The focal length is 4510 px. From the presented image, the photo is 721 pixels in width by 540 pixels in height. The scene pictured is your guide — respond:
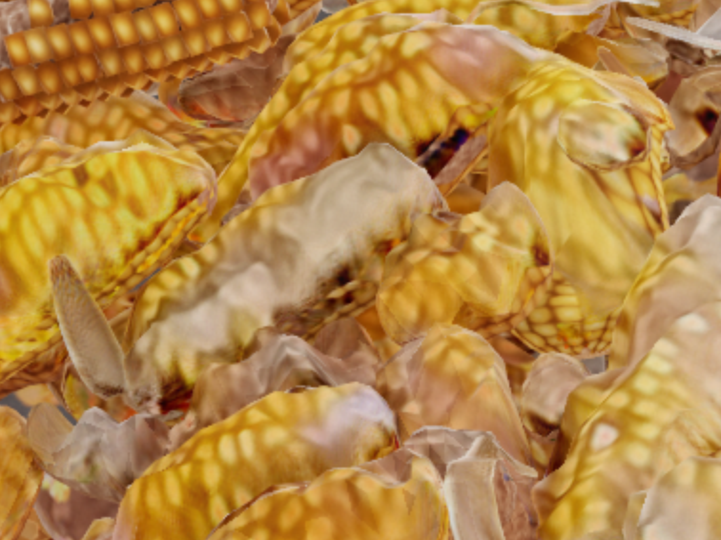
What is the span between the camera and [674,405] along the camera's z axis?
3.235 ft

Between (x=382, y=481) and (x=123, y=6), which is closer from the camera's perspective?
(x=382, y=481)

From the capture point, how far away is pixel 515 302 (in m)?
1.013

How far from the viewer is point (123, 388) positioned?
3.381 ft

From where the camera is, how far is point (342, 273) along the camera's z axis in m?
1.025

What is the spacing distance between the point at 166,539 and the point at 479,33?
148 mm

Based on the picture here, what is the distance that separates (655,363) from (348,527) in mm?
85

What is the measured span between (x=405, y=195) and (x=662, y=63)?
0.387 ft

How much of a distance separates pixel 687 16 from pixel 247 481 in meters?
0.207

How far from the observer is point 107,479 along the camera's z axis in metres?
1.020

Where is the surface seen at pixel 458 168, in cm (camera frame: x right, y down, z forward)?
(2.3, -2.4, 105.3)

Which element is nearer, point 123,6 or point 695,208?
point 695,208

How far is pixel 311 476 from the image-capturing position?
98.5 centimetres

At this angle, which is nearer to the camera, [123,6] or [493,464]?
[493,464]

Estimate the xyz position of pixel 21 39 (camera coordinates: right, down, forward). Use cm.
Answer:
(-8.3, -5.7, 111.3)

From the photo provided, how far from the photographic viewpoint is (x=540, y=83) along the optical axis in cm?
104.4

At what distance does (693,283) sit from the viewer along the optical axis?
3.312 feet
